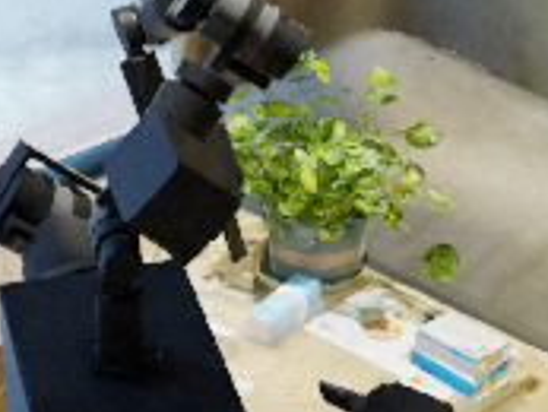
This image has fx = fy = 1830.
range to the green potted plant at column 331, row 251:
242 cm
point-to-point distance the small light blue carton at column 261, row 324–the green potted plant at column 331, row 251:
15 cm
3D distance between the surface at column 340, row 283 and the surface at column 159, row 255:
25 cm
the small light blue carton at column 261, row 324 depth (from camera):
234 cm
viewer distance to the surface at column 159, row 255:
249 cm
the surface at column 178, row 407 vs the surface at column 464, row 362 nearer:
The surface at column 178, row 407
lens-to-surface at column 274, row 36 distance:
197 cm
